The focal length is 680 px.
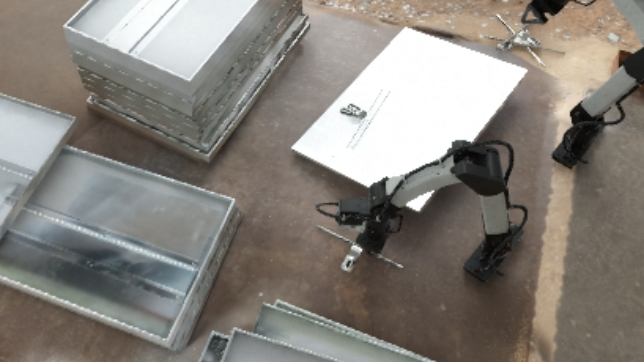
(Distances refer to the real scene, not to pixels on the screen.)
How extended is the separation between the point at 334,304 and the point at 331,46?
918 mm

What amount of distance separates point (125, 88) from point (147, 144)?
193 millimetres

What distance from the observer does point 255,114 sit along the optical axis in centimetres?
208.8

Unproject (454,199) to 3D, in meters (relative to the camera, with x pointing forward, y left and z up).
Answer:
(1.955, -0.368, -0.050)

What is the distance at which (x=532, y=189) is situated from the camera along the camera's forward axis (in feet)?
6.525

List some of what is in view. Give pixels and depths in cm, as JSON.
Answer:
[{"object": "silver metal panel", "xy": [408, 139], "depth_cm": 197.5}]

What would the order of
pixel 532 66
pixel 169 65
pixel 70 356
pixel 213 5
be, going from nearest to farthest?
pixel 70 356
pixel 169 65
pixel 213 5
pixel 532 66

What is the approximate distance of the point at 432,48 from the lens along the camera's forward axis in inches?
87.19

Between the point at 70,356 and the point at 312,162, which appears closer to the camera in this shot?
the point at 70,356

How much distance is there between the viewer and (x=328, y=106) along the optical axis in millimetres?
2120

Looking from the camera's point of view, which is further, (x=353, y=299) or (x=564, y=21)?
(x=564, y=21)

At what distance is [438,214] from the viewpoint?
1923 millimetres

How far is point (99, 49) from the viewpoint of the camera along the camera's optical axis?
179.2 centimetres

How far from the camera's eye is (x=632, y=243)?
74.72 inches

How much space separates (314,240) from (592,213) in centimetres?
76.8

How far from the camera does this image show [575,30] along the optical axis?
2.367 metres

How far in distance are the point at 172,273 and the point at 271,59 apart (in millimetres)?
790

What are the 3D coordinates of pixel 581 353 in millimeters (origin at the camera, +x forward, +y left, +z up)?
(1738, -631, -422)
